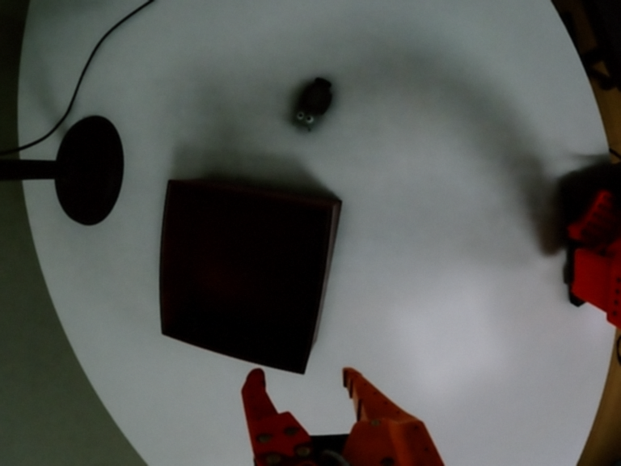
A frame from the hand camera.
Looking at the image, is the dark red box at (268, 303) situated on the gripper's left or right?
left
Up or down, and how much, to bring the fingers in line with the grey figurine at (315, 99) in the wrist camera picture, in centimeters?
17.6cm up
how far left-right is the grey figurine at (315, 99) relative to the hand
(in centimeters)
0.2cm left
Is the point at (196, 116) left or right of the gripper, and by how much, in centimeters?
10.3cm left
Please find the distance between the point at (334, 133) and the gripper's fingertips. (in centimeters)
16.7cm
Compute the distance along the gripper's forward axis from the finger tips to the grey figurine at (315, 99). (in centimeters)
5.5cm
